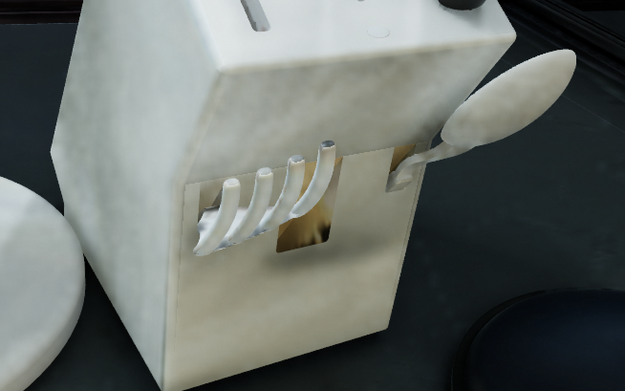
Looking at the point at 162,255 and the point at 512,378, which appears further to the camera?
the point at 512,378

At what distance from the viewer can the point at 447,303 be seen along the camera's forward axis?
258mm

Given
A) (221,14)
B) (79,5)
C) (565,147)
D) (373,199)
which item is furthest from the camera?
(79,5)

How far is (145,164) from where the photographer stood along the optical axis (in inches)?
7.14

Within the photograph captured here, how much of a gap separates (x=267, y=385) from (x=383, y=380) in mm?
34

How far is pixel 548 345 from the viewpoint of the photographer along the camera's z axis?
0.224 meters

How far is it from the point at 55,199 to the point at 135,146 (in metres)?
0.111

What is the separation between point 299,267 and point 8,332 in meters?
0.080

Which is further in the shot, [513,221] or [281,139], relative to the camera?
[513,221]

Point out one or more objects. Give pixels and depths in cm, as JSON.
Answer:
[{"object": "toy spoon", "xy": [530, 84], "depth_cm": 16.3}, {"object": "toy fork", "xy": [213, 234], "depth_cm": 13.3}]

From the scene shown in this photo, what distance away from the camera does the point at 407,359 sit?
0.232m

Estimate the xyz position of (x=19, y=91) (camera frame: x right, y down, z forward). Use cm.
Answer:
(-13.7, -4.9, 35.8)

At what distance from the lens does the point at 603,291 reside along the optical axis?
25.6 centimetres

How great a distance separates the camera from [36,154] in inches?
12.18

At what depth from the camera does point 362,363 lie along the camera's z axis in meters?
0.228

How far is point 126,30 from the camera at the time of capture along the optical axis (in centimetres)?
17.7

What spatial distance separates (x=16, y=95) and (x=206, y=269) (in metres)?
0.212

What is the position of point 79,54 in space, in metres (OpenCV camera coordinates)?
(-0.064, -0.039, 0.214)
